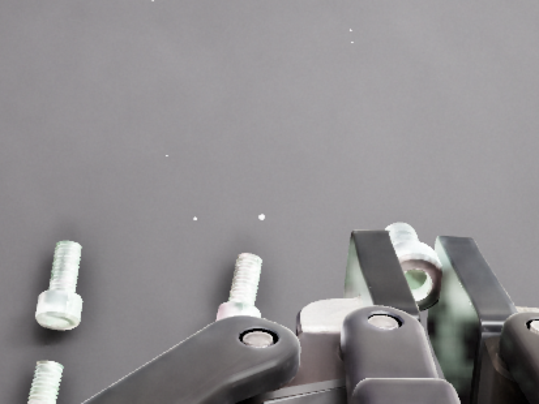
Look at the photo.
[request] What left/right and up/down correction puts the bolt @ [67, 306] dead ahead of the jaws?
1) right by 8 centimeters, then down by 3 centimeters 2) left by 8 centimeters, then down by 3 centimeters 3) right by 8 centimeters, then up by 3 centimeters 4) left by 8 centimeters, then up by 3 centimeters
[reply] 2
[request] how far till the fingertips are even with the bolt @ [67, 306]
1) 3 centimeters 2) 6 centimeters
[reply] 2
